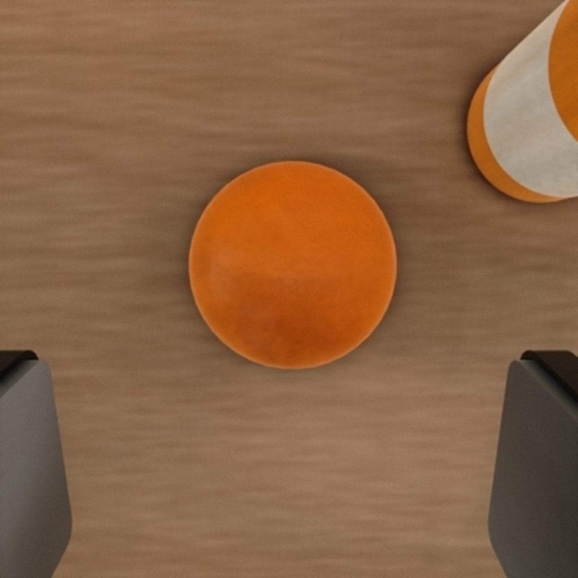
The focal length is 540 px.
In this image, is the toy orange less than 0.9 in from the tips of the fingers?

No

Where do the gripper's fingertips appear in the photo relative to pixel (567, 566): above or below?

Above

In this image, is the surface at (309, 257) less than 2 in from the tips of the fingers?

Yes

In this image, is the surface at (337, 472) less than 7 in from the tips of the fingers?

Yes

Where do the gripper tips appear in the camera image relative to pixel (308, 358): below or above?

Below

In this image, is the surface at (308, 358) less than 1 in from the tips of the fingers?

No

